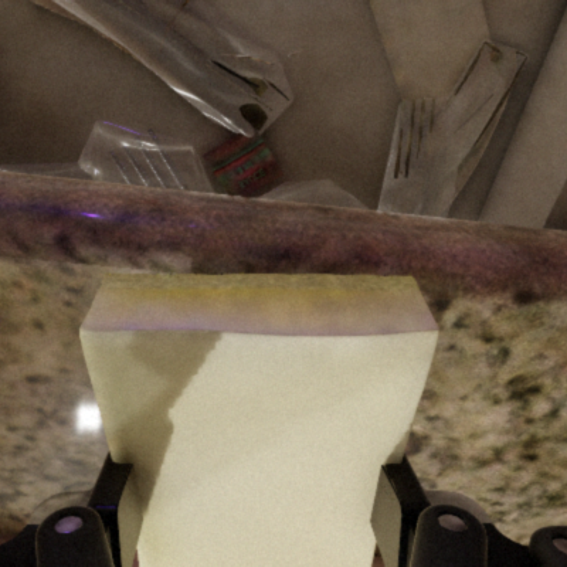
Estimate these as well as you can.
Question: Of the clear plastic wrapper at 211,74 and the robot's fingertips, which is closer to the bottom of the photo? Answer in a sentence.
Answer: The robot's fingertips are nearer the bottom of the photo than the clear plastic wrapper at 211,74.

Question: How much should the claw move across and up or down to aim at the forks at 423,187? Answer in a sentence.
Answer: Move 0.089 metres right and 0.063 metres up to align with the forks at 423,187.

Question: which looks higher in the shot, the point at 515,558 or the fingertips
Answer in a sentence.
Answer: The fingertips are higher in the shot.

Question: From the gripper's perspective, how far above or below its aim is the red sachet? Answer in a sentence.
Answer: It's 0.077 metres up.

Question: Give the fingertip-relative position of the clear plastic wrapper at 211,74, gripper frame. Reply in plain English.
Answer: 0.018 metres left, 0.115 metres up and 0.123 metres forward to reach the clear plastic wrapper at 211,74.

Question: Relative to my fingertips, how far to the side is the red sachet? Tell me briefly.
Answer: For the red sachet: 0.007 metres left.

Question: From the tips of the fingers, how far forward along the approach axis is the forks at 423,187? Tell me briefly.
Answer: Roughly 0.143 metres ahead of the tips.

